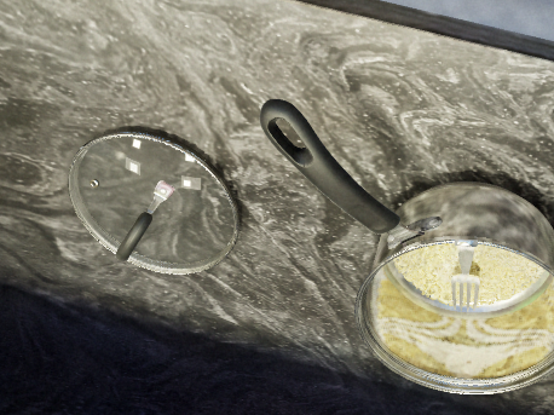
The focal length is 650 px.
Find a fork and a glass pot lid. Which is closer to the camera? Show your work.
Fork: at (466, 249), depth ≈ 48.6 cm
Glass pot lid: at (179, 197), depth ≈ 58.1 cm
Depths: 48.6 < 58.1
Closer: fork
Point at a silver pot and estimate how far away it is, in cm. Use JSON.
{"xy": [473, 363], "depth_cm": 57.7}
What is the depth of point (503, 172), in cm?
53.8
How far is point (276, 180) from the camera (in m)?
0.583
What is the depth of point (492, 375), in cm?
56.1
